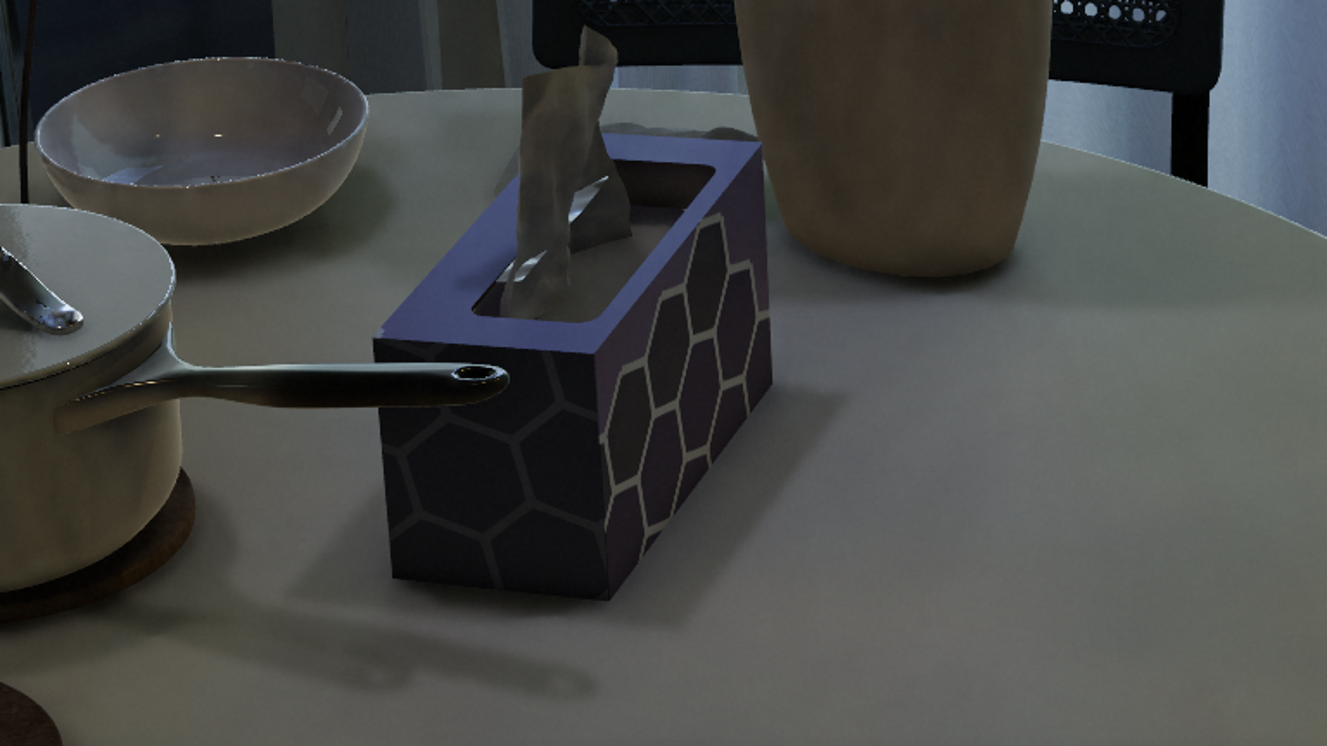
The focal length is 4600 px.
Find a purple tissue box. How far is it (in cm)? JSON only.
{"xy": [617, 385], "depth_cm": 203.6}
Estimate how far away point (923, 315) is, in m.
2.31
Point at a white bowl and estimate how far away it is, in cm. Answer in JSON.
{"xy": [178, 123], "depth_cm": 252.0}
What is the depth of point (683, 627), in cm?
203.1
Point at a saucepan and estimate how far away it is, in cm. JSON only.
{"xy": [121, 463], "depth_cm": 205.9}
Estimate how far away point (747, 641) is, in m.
2.02
